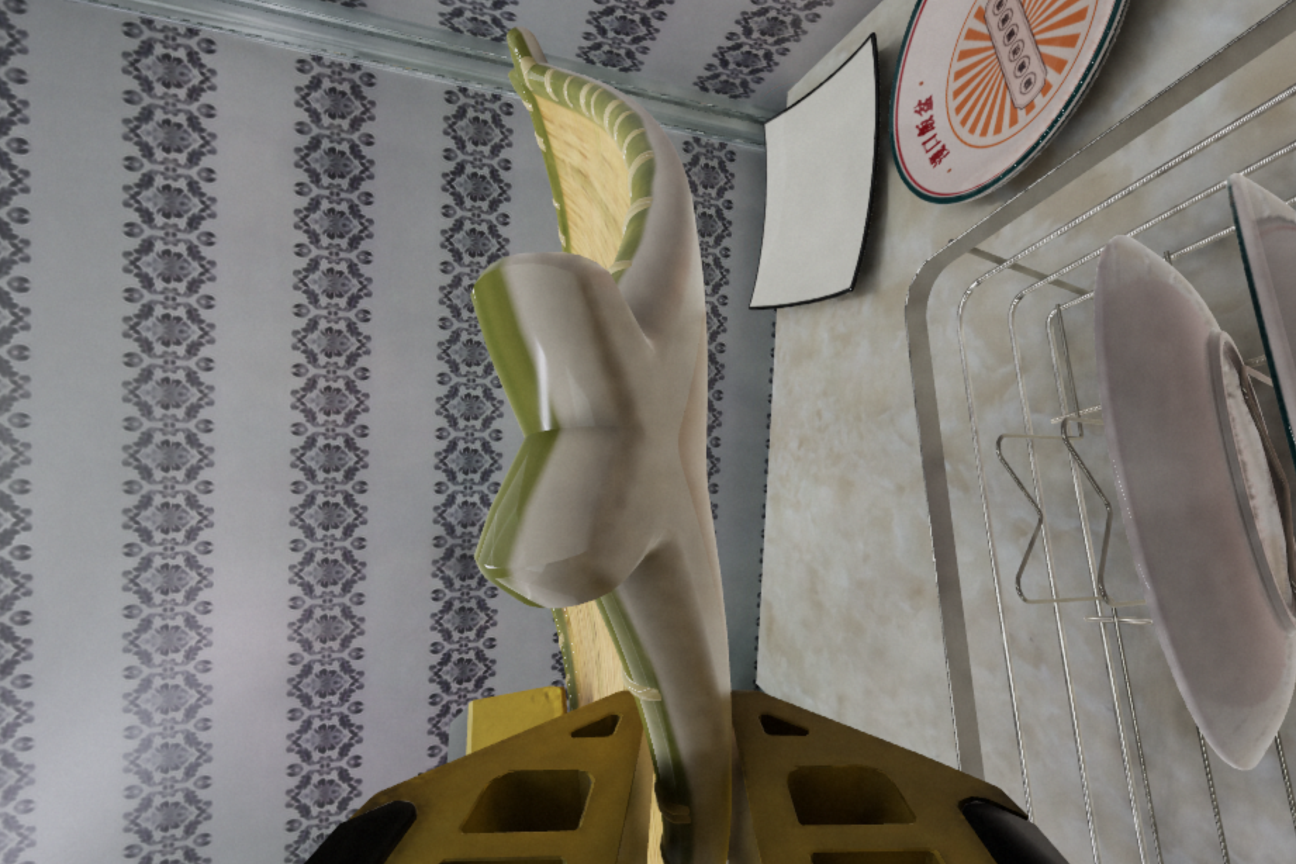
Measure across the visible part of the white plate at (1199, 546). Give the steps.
Real size: about 15.9 cm
Edge pixels: (1136, 240), (1264, 754)
Size in the image = sqrt((1264 - 1136)^2 + (754 - 240)^2) = 530 px
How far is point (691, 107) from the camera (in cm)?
73.4
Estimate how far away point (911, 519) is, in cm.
50.6
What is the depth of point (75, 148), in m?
0.56
